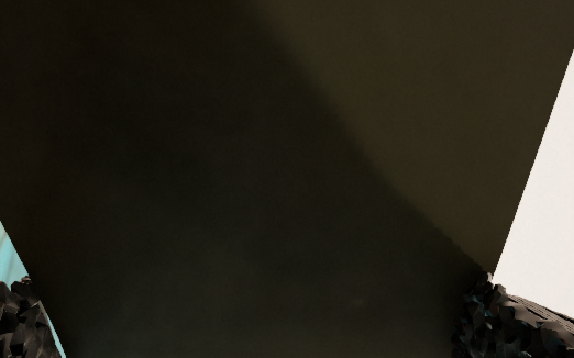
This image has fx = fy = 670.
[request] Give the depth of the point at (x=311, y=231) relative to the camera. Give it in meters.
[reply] 0.078
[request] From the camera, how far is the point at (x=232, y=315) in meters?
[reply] 0.089
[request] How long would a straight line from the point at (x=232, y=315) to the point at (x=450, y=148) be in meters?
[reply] 0.038
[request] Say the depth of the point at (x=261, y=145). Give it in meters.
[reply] 0.070
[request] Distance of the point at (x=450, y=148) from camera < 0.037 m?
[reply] No
